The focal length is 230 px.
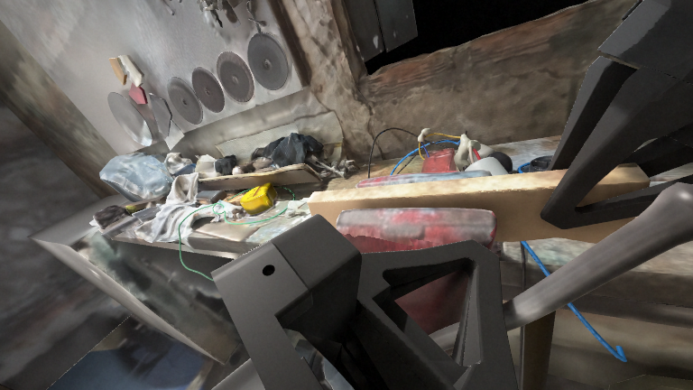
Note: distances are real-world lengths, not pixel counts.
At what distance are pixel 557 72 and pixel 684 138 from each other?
391 mm

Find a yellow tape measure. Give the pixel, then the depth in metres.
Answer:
(255, 205), 0.499 metres

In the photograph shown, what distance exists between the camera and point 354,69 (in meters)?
0.511

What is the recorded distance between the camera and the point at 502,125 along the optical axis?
1.425 feet

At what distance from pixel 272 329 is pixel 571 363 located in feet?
3.743

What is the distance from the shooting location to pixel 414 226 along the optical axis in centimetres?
14.5

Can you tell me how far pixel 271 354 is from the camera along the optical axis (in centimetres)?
3.6

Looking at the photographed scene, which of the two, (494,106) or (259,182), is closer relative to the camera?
(494,106)

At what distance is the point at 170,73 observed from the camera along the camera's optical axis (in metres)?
0.660

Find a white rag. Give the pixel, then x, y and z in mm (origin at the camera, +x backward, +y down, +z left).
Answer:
(177, 201), at (-641, 19, 463)

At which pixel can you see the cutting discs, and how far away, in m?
[263, 47], 0.491 m

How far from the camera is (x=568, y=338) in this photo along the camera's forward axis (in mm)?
693

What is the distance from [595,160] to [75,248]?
1345mm

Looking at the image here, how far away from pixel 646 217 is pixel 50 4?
1289mm

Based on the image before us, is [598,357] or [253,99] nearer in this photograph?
[253,99]

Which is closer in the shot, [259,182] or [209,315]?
[259,182]

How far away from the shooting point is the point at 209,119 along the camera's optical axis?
27.66 inches

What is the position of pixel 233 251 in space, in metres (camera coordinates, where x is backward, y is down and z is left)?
(-0.473, 0.114, 0.229)

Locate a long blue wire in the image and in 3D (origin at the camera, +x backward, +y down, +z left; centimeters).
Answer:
[591,329], at (-19.7, 11.4, -20.6)

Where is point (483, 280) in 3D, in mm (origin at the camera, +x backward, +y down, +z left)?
(-96, 35, -56)

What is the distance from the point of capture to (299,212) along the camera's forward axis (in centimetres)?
44.4
